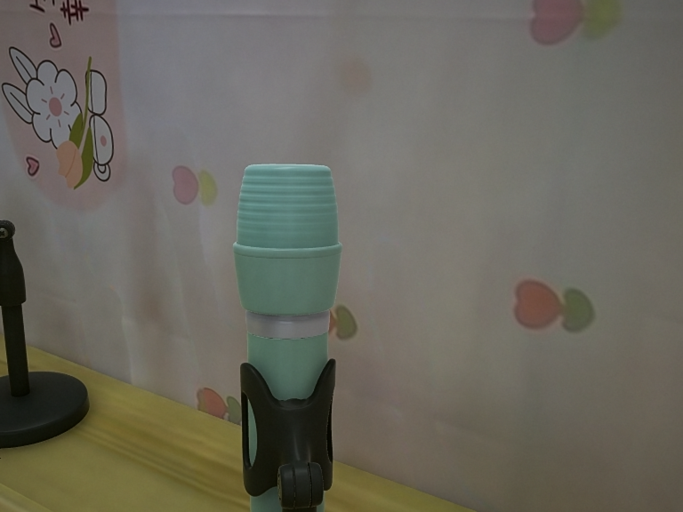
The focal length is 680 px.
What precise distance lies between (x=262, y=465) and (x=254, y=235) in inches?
3.75

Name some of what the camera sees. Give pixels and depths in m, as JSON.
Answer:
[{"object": "mint green microphone", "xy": [285, 314], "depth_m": 0.273}]

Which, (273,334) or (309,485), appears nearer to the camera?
(309,485)

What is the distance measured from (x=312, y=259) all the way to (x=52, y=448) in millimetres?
416

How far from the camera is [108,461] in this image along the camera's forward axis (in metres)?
0.56

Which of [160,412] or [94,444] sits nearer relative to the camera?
[94,444]

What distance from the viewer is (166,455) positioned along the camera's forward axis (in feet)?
1.88

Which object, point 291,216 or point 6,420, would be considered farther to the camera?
point 6,420

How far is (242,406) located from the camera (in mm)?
295

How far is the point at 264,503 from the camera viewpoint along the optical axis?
11.39 inches

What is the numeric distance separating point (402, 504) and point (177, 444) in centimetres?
20.0

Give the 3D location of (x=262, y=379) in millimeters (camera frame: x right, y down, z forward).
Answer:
(-32, 50, 279)

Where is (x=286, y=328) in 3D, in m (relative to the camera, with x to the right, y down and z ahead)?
(-0.022, 0.029, 0.276)

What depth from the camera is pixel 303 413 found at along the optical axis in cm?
27.7

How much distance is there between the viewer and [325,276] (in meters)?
0.28

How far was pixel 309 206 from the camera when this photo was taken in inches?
10.58

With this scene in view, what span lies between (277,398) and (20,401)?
1.379ft

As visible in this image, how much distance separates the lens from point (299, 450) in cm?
26.9
